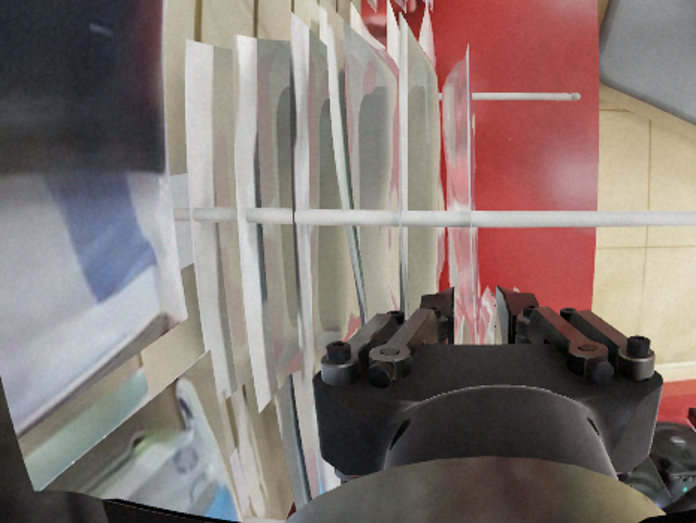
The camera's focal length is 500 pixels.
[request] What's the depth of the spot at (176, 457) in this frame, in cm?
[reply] 14.4 centimeters
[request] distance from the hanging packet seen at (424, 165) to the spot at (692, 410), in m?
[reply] 1.394 meters
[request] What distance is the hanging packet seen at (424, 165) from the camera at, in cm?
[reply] 25.1 centimeters
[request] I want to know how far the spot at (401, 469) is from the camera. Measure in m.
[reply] 0.053 meters
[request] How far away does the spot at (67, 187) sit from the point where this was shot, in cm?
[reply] 9.7 centimeters
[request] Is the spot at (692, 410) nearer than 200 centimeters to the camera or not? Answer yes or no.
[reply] yes
